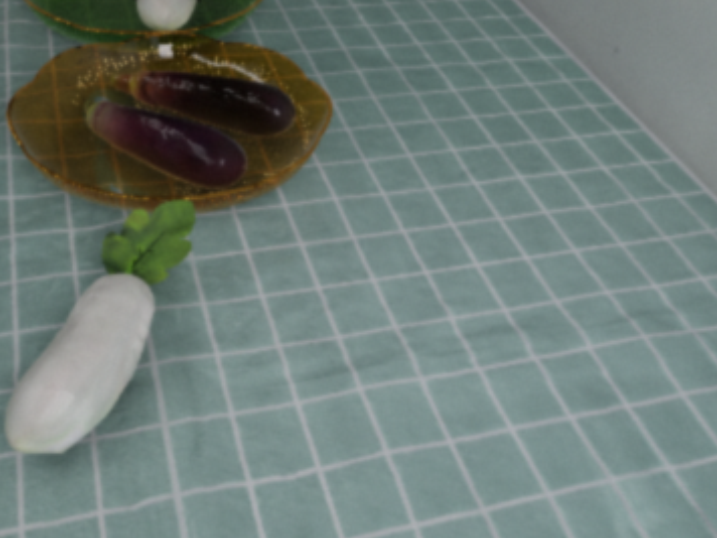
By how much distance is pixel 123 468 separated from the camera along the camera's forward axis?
50.7 centimetres

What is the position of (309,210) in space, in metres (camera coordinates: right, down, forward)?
(-0.037, -0.044, 0.695)

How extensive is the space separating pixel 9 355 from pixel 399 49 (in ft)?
1.669

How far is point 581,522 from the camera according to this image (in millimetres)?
509

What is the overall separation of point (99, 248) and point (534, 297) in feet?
0.996

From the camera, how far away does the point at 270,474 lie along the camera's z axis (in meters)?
0.514

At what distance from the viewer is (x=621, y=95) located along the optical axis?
881 millimetres

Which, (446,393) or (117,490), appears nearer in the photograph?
(117,490)

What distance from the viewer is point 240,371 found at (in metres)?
0.566

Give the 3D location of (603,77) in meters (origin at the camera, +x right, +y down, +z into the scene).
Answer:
(0.241, -0.189, 0.906)

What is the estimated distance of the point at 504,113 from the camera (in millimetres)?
830

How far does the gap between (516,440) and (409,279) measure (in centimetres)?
14.6

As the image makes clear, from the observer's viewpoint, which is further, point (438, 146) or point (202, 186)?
point (438, 146)

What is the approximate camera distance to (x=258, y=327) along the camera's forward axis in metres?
0.596

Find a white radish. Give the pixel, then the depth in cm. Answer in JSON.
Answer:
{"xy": [119, 335], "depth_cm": 51.1}

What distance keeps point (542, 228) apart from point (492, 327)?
0.402 ft

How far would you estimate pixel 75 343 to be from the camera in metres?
0.500

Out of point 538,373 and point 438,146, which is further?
point 438,146
